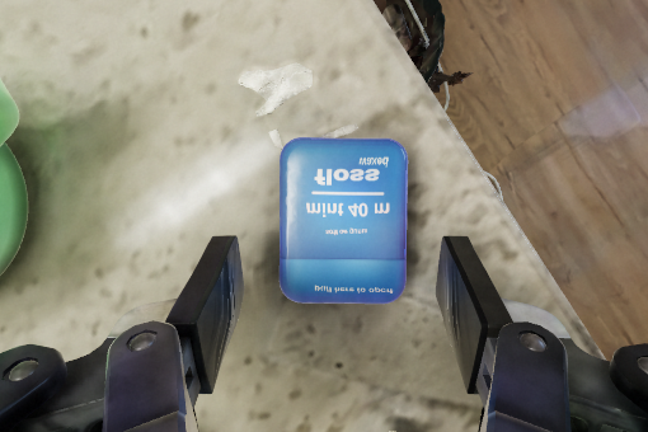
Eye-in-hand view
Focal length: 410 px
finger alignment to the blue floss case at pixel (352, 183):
right: 0.1 inches and up: 0.8 inches
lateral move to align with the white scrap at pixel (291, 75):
left: 0.6 inches
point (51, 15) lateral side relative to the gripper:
left
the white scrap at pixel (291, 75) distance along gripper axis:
1.4 inches
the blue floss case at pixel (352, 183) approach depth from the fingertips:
0.3 inches
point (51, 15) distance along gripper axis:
1.8 inches
